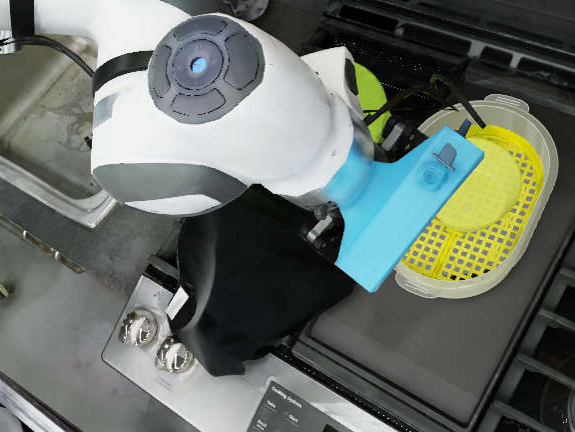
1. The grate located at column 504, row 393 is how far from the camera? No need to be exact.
roughly 71 centimetres
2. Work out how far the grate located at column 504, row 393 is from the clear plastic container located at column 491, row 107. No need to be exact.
roughly 34 centimetres
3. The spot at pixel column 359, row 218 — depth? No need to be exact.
roughly 48 centimetres
